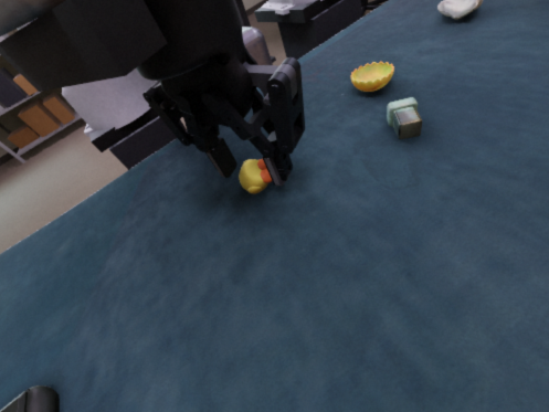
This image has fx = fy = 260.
<question>Where along the depth axis is the white pouch @ (471, 0), counting from the camera?</question>
<answer>323 millimeters</answer>
<question>Is point (515, 106) farther from the camera than point (443, 83)?</question>
<answer>no</answer>
<question>Find the depth of the yellow scalloped dish @ (377, 72).</question>
<answer>307 millimeters</answer>
